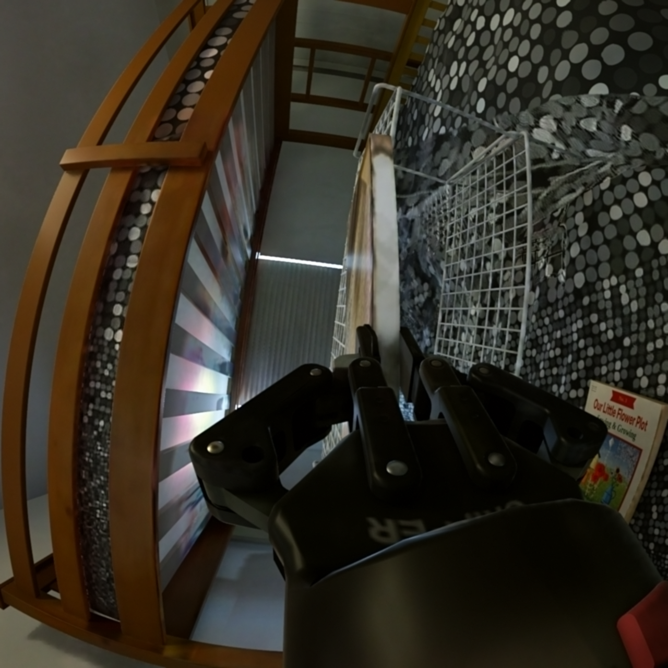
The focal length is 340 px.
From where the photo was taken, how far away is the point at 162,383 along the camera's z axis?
0.53m

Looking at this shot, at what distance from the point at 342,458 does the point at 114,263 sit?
69.8 cm

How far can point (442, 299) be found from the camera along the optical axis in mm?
604

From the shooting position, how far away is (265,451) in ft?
0.27

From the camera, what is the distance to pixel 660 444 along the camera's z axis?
0.824ft

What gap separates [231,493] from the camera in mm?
78

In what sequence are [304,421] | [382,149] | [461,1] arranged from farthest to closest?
[461,1] > [382,149] > [304,421]

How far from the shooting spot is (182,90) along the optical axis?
68.8 centimetres

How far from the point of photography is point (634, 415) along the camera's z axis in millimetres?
285

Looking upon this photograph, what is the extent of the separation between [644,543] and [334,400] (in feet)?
1.44

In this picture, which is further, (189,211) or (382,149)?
(189,211)

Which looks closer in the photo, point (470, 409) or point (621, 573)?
point (621, 573)

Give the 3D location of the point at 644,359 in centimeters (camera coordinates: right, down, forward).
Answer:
(37.8, 3.1, 29.3)

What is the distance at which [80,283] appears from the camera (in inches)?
21.23

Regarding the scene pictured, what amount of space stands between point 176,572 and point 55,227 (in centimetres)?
98.0

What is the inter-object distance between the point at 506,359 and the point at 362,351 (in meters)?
0.55

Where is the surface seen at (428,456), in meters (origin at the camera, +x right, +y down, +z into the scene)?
(0.025, 0.032, 0.083)
